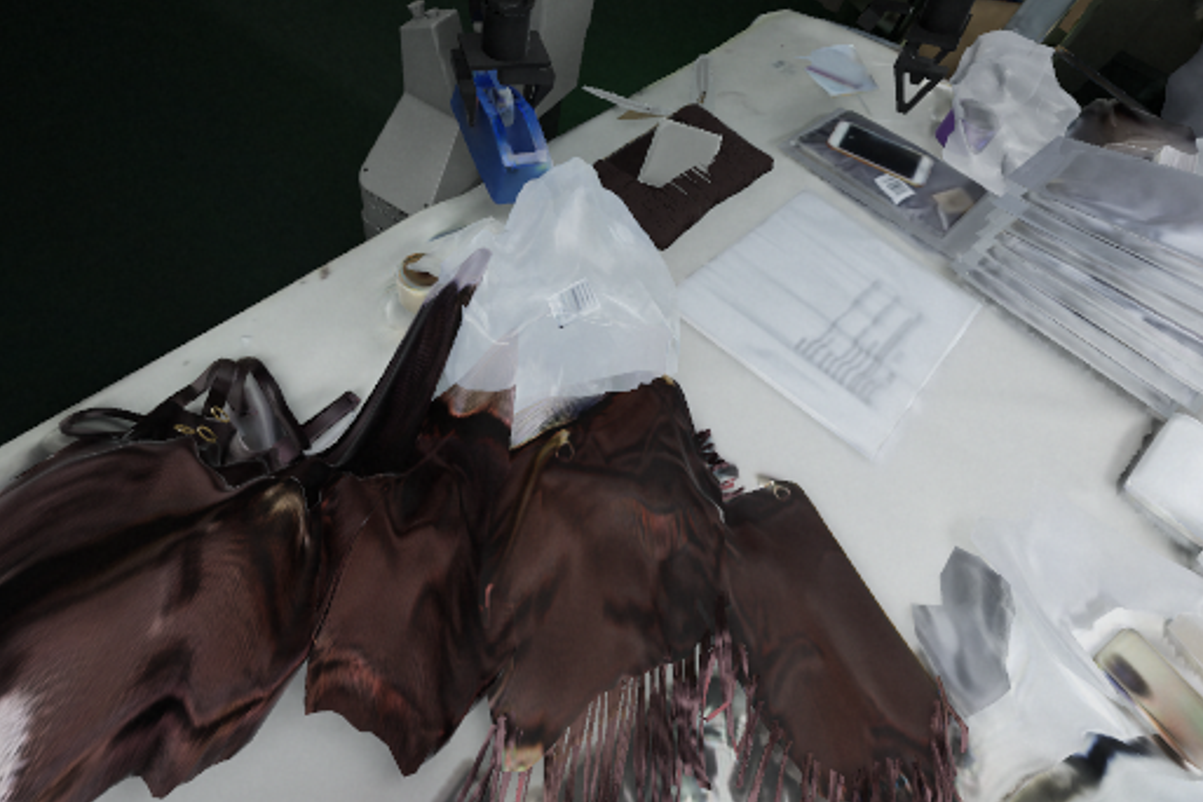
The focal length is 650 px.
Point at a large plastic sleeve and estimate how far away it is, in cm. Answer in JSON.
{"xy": [836, 294], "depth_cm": 89.8}
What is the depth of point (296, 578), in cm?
53.0
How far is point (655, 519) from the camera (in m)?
0.654
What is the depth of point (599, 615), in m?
0.615
